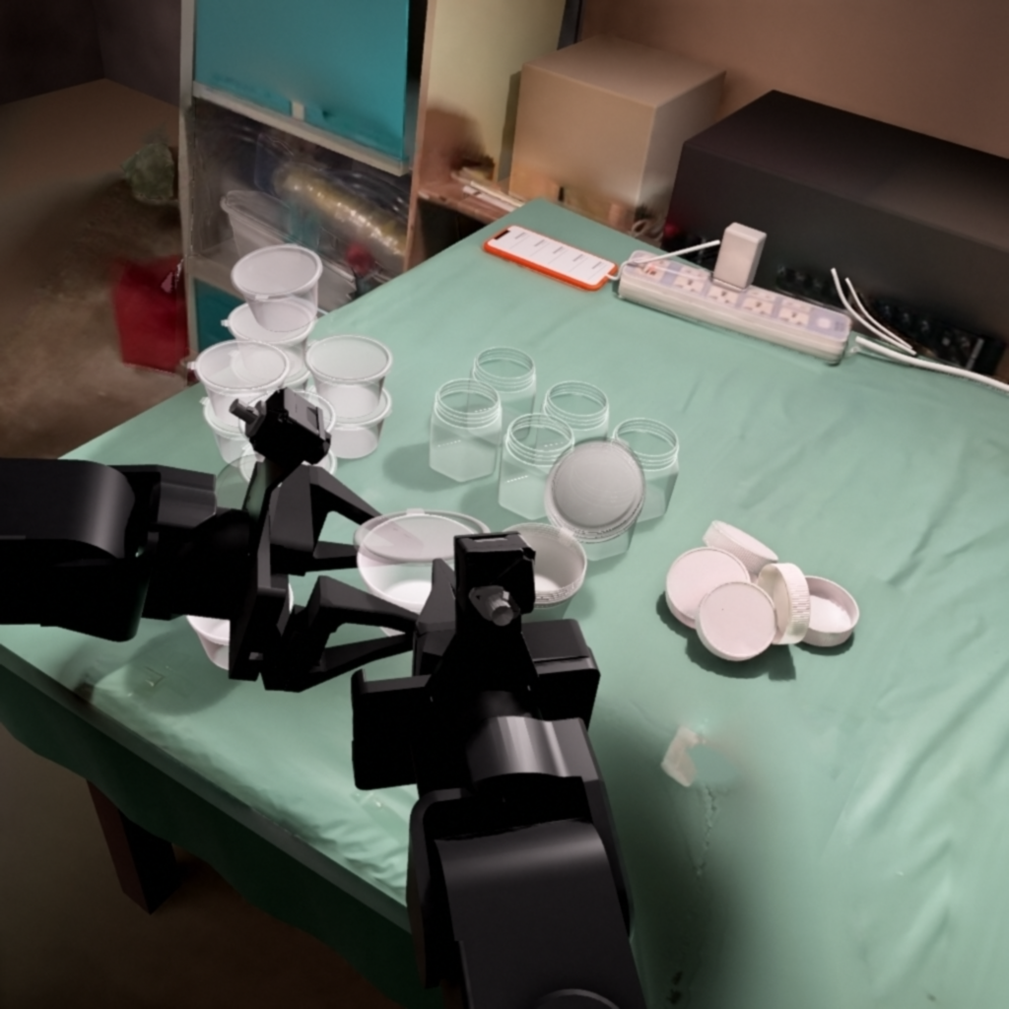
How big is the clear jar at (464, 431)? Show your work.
Physical span ~ 8.7 cm
Opposite edges: (463, 481), (467, 378)
Span in the image = sqrt((467 - 463)**2 + (481 - 378)**2) = 103 px
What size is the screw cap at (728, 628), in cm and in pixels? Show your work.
Physical span ~ 5.8 cm
Opposite edges: (708, 649), (765, 592)
Span in the image = sqrt((765 - 708)**2 + (649 - 592)**2) = 81 px
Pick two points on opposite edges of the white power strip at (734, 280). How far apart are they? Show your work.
Physical span ~ 10.7 cm
Opposite edges: (720, 327), (750, 228)
Span in the image = sqrt((750 - 720)**2 + (327 - 228)**2) = 103 px
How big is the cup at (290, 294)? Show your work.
Physical span ~ 7.5 cm
Opposite edges: (260, 248), (309, 322)
Span in the image = sqrt((309 - 260)**2 + (322 - 248)**2) = 89 px
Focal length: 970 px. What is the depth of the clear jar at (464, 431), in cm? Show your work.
Depth = focal length * physical span / span in the image = 970 * 8.7 / 103 = 81.9 cm
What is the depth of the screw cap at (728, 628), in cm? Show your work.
Depth = focal length * physical span / span in the image = 970 * 5.8 / 81 = 69.5 cm
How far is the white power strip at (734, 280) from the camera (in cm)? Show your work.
Depth = focal length * physical span / span in the image = 970 * 10.7 / 103 = 100.8 cm
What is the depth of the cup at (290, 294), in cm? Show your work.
Depth = focal length * physical span / span in the image = 970 * 7.5 / 89 = 81.7 cm
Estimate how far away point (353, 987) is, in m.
1.04
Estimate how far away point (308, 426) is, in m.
0.44
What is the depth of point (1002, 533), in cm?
83.8
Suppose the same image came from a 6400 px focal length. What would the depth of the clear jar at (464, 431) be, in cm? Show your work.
Depth = focal length * physical span / span in the image = 6400 * 8.7 / 103 = 540.6 cm
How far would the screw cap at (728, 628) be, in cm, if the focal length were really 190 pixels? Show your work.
Depth = focal length * physical span / span in the image = 190 * 5.8 / 81 = 13.6 cm
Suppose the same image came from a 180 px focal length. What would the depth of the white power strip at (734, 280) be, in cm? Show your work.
Depth = focal length * physical span / span in the image = 180 * 10.7 / 103 = 18.7 cm
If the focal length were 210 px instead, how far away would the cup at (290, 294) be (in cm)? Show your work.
Depth = focal length * physical span / span in the image = 210 * 7.5 / 89 = 17.7 cm
